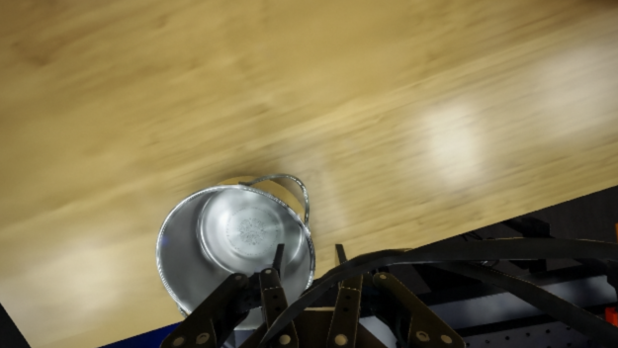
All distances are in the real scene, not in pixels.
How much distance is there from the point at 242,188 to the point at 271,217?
0.228 feet

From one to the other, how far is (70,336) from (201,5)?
0.368 metres

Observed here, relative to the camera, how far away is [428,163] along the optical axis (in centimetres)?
22.1

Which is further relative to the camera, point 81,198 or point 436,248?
point 81,198

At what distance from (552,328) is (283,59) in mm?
457

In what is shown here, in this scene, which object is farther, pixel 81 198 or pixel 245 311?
pixel 81 198

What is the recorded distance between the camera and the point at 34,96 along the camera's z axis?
209mm

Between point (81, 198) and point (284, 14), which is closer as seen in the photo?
point (284, 14)

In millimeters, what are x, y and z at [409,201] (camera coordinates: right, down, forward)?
(97, 26, 228)

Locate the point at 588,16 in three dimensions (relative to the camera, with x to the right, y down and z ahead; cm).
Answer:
(23.1, -13.0, 19.7)

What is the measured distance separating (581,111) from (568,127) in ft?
0.055

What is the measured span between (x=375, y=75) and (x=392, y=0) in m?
0.059

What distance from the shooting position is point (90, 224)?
0.233 metres

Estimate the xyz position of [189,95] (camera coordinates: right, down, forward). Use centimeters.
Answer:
(-10.6, -7.0, 20.9)

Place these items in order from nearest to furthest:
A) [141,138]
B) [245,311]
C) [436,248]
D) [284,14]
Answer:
1. [436,248]
2. [245,311]
3. [284,14]
4. [141,138]

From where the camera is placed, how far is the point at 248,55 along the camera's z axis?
0.665ft

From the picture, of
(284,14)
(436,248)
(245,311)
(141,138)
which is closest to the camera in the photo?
(436,248)

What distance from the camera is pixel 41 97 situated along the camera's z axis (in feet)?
0.687

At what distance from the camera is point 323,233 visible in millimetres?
235

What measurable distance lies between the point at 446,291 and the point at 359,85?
0.311m

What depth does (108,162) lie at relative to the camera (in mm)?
221

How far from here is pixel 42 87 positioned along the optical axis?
0.682 ft

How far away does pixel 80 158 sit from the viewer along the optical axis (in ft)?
0.723
